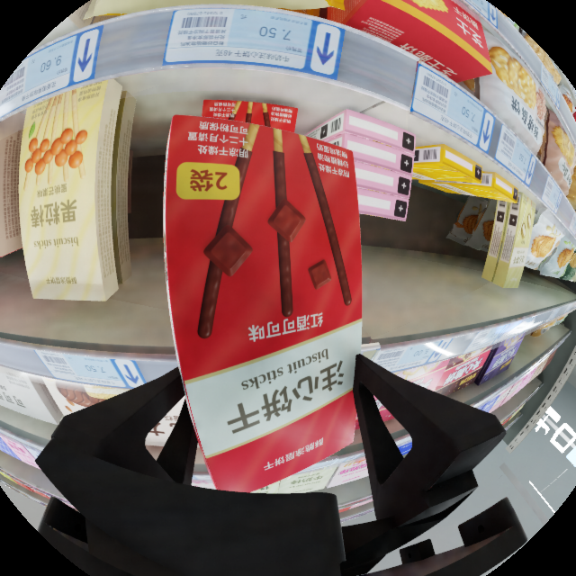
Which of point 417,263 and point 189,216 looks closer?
point 189,216

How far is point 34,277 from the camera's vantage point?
11.2 cm

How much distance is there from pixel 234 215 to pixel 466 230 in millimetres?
586

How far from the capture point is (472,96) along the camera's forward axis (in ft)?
0.33

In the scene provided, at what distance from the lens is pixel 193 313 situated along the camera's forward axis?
0.226 feet

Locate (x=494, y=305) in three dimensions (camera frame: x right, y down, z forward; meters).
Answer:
(0.304, 0.026, 0.263)

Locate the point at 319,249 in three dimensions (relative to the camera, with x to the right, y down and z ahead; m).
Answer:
(0.012, -0.015, 0.091)

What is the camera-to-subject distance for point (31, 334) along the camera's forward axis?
0.354ft

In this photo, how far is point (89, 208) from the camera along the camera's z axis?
0.361ft

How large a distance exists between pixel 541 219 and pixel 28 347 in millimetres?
657

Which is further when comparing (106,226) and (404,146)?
(404,146)

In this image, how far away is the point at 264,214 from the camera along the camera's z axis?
0.08 metres

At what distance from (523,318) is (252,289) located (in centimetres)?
37.9

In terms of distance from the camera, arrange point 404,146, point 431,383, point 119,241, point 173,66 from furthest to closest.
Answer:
point 431,383, point 404,146, point 119,241, point 173,66

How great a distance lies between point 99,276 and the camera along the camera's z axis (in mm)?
127

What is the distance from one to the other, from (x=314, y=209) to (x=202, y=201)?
1.66 inches

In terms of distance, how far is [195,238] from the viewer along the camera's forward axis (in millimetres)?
67
